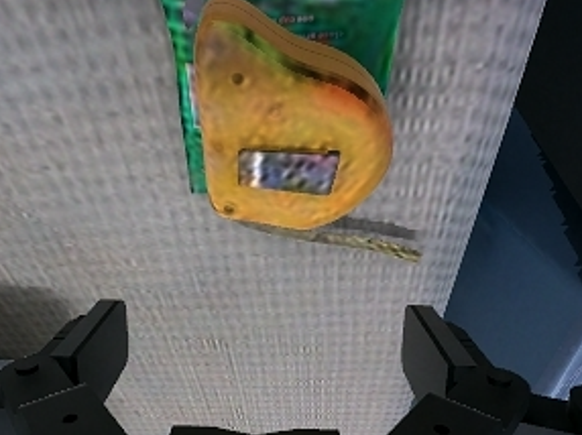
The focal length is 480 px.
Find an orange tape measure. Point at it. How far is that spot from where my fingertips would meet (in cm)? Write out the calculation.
Where the fingertips would meet: at (264, 322), depth ≈ 15.5 cm
Orange tape measure: at (316, 112), depth ≈ 15.4 cm
Forward = object depth - fingertip depth = 15.4 - 15.5 = -0.1 cm
Right of the fingertips ≈ 1.7 cm
Down from the fingertips ≈ -6.7 cm
Total distance = sqrt(forward^2 + right^2 + down^2) = sqrt((-0.1)^2 + 1.7^2 + (-6.7)^2) = 6.9 cm
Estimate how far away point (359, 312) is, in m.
0.293
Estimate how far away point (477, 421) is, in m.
0.081
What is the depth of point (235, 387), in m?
0.367
